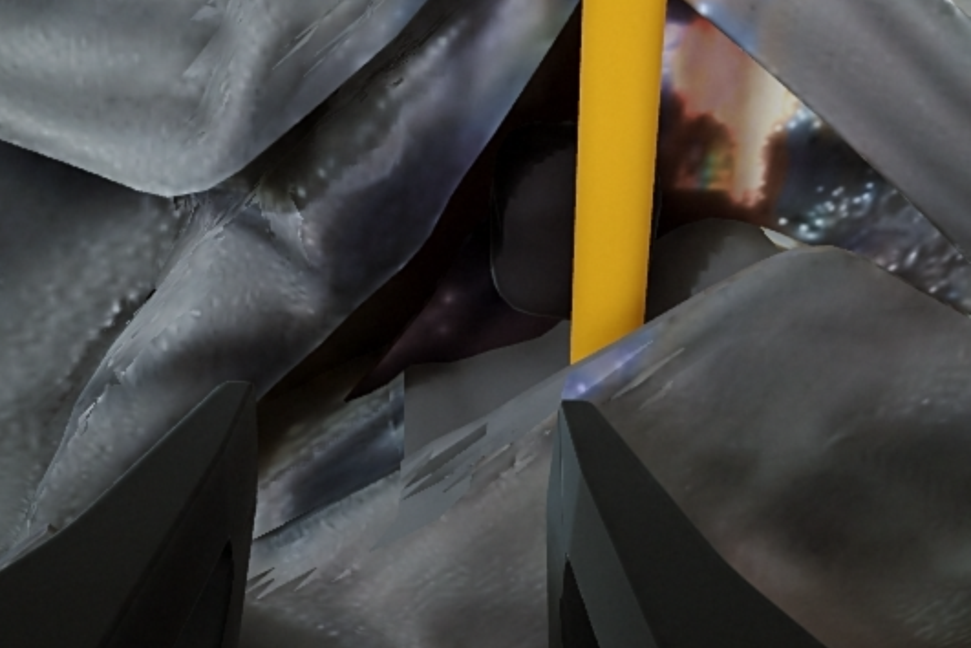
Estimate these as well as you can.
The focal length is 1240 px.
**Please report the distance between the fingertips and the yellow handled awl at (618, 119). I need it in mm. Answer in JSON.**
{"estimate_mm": 72}

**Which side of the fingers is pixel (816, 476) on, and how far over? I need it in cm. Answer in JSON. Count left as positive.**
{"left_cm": -6.5}

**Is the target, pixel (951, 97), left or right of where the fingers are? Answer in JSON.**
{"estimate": "right"}

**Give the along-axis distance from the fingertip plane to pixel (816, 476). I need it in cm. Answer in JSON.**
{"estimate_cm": 6.2}

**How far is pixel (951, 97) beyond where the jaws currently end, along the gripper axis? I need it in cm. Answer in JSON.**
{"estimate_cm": 5.9}

